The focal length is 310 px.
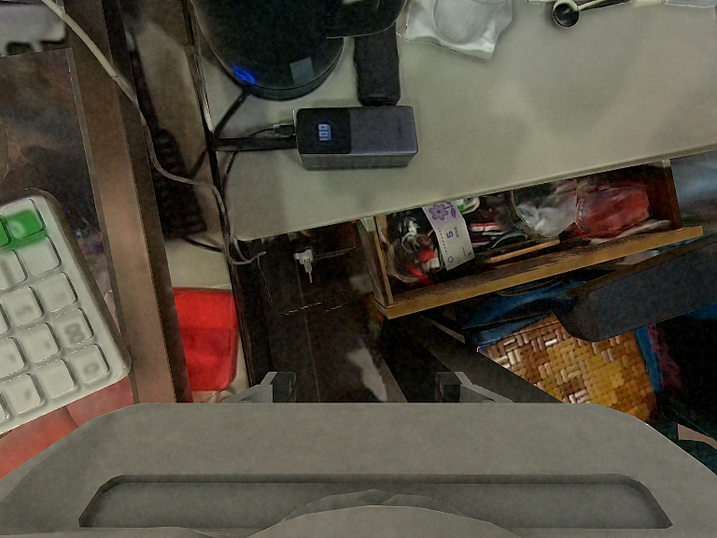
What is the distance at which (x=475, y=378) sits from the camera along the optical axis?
0.492 metres

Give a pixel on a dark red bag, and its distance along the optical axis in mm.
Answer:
(608,205), 513 mm

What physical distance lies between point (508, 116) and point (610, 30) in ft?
0.594

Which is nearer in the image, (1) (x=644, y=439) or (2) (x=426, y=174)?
(1) (x=644, y=439)

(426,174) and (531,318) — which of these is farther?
(531,318)

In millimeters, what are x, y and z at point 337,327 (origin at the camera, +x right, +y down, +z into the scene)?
(-76, 212, 1117)

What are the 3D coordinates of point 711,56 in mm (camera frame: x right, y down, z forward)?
(477, -287, 416)

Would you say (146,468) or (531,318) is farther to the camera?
(531,318)

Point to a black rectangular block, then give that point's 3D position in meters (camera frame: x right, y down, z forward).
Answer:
[374, 64], at (0.020, -0.244, 0.369)

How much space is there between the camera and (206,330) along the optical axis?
1.270 ft

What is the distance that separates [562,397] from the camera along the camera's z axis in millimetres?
721

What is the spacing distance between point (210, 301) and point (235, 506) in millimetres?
348

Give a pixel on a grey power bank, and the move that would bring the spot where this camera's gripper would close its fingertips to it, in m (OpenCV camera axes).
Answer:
[317,134], offset (-0.047, -0.206, 0.152)

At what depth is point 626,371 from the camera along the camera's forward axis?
73.5 cm

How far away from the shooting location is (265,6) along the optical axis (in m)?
0.237

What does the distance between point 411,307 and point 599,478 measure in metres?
0.355

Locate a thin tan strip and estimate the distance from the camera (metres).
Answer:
(512, 250), 0.497 metres

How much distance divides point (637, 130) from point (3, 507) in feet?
1.999

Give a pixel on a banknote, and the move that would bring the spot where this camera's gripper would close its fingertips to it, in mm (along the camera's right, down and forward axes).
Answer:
(447, 217), offset (148, -152, 350)

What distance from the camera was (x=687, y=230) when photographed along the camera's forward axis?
479 mm

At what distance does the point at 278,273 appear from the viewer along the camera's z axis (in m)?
0.683

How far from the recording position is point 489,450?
0.310 feet
